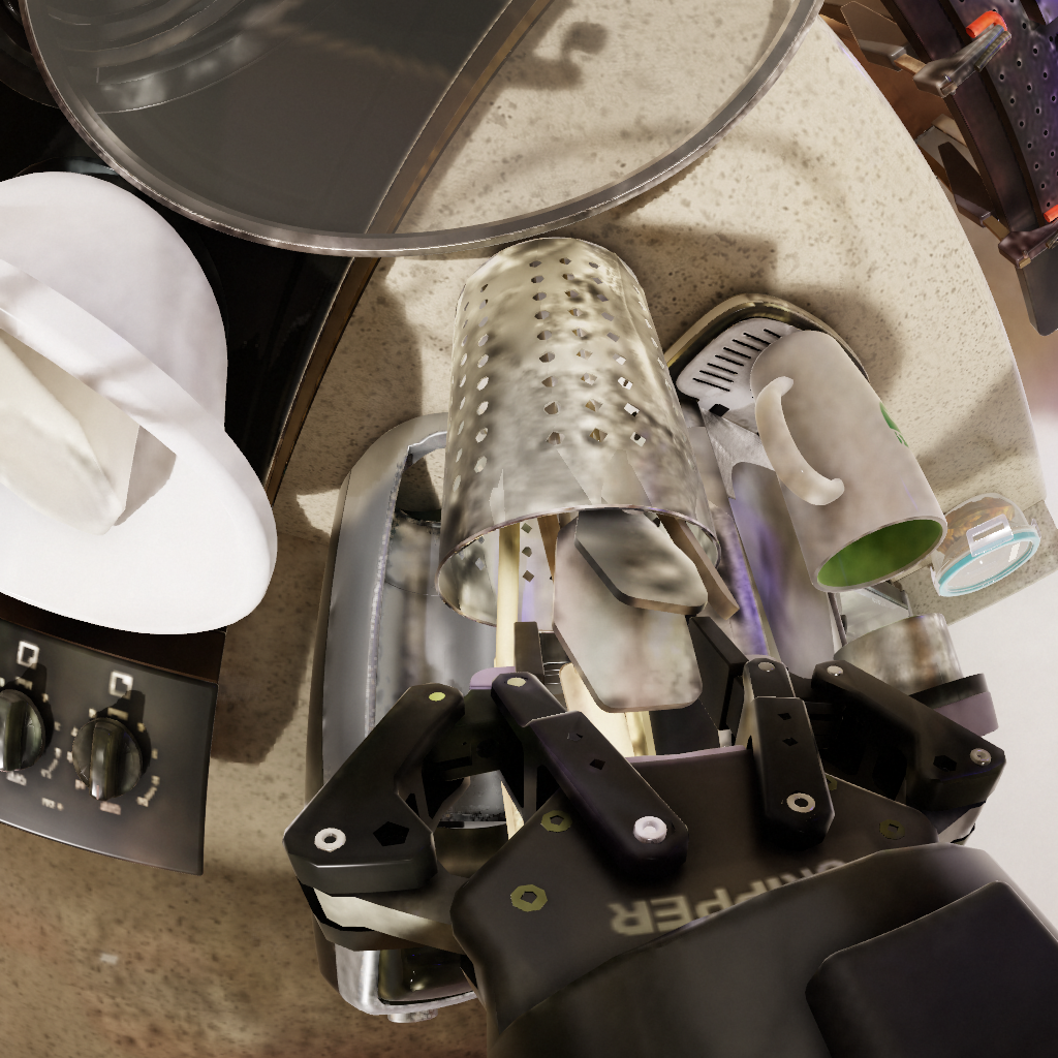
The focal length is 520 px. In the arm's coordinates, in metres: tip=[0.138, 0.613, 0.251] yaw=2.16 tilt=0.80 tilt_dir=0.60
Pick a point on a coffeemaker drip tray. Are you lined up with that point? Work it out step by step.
Coffeemaker drip tray: at (728, 375)
Where the gripper would land, going straight down: (571, 330)
Gap right in the picture ~ 0.115 m
Gap up in the picture ~ -0.056 m
Picture right, in the arm's axes = (cos(yaw), sin(yaw)) = (cos(2.16), sin(2.16)) = (-0.556, 0.831)
Picture up, in the arm's axes = (-sin(yaw), cos(yaw)) = (-0.831, -0.556)
Move = gap right * picture right + gap up * picture up = 0.115 * (-0.556, 0.831) + (-0.056) * (-0.831, -0.556) = (-0.017, 0.127) m
Goal = tip + move = (0.138, 0.613) + (-0.017, 0.127) = (0.121, 0.740) m
Length of the move = sqrt((-0.017)**2 + 0.127**2) = 0.128 m
Lined up (within 0.02 m)? 0.128 >= 0.02, so no
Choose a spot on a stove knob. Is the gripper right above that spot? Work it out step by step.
Stove knob: at (107, 743)
Where the gripper would land, going straight down: (571, 330)
Gap right in the picture ~ -0.276 m
Gap up in the picture ~ -0.092 m
Picture right, in the arm's axes = (cos(yaw), sin(yaw)) = (cos(2.16), sin(2.16)) = (-0.556, 0.831)
Picture up, in the arm's axes = (-sin(yaw), cos(yaw)) = (-0.831, -0.556)
Move = gap right * picture right + gap up * picture up = -0.276 * (-0.556, 0.831) + (-0.092) * (-0.831, -0.556) = (0.230, -0.178) m
Goal = tip + move = (0.138, 0.613) + (0.230, -0.178) = (0.368, 0.435) m
Length of the move = sqrt(0.230**2 + (-0.178)**2) = 0.291 m
Lined up (within 0.02 m)? 0.291 >= 0.02, so no
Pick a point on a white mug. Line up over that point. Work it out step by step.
White mug: at (807, 441)
Where the gripper would land, going straight down: (571, 330)
Gap right in the picture ~ 0.129 m
Gap up in the picture ~ -0.026 m
Picture right, in the arm's axes = (cos(yaw), sin(yaw)) = (cos(2.16), sin(2.16)) = (-0.556, 0.831)
Picture up, in the arm's axes = (-sin(yaw), cos(yaw)) = (-0.831, -0.556)
Move = gap right * picture right + gap up * picture up = 0.129 * (-0.556, 0.831) + (-0.026) * (-0.831, -0.556) = (-0.050, 0.122) m
Goal = tip + move = (0.138, 0.613) + (-0.050, 0.122) = (0.088, 0.735) m
Length of the move = sqrt((-0.050)**2 + 0.122**2) = 0.132 m
Lined up already (within 0.02 m)? 0.132 >= 0.02, so no
